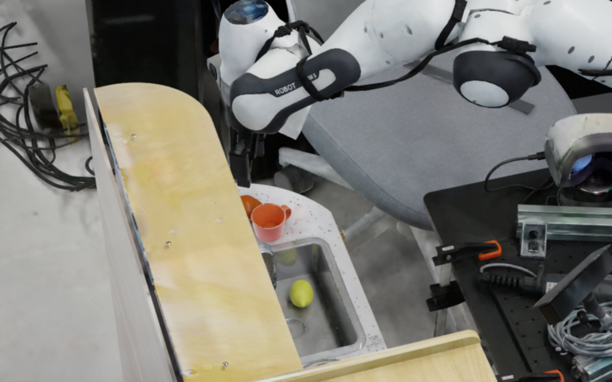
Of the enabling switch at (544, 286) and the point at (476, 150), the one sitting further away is the point at (476, 150).
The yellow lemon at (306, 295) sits 3.1 m from the camera.
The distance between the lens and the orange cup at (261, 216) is 3.2 m.
